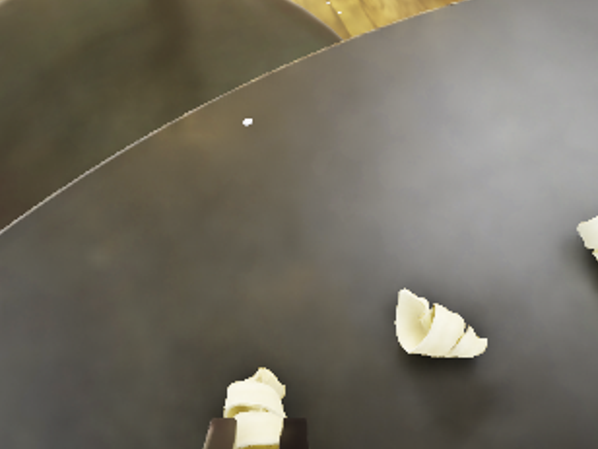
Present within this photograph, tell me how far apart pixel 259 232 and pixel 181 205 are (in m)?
0.031

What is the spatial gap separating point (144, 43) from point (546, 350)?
0.464 meters

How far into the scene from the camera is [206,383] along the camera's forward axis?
20.9 cm

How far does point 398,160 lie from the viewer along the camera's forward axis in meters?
0.232

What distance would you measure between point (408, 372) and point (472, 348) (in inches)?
0.93

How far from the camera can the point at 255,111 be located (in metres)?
0.237

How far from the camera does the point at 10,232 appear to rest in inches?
8.78

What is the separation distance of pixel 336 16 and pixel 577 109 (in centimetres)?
95.1

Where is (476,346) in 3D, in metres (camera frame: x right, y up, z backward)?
(0.058, -0.040, -0.202)

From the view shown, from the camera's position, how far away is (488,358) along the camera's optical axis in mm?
212

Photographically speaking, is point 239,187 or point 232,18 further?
point 232,18

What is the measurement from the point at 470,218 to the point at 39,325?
161mm

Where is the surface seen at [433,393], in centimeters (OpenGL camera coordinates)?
(4.6, -5.8, -20.9)

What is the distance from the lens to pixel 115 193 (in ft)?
0.746

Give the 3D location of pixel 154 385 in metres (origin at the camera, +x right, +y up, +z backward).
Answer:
(-0.050, -0.056, -0.209)

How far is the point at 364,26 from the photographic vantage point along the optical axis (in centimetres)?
111.8

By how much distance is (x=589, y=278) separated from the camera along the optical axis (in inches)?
8.65

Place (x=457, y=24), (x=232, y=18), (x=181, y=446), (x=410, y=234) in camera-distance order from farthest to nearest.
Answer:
1. (x=232, y=18)
2. (x=457, y=24)
3. (x=410, y=234)
4. (x=181, y=446)

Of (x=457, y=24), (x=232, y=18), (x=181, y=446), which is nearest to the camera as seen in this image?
(x=181, y=446)

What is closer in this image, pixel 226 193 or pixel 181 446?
pixel 181 446

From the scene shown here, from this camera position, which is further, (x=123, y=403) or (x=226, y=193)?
(x=226, y=193)

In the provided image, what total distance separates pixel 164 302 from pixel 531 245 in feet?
0.441

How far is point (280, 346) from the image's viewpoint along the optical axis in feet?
0.697
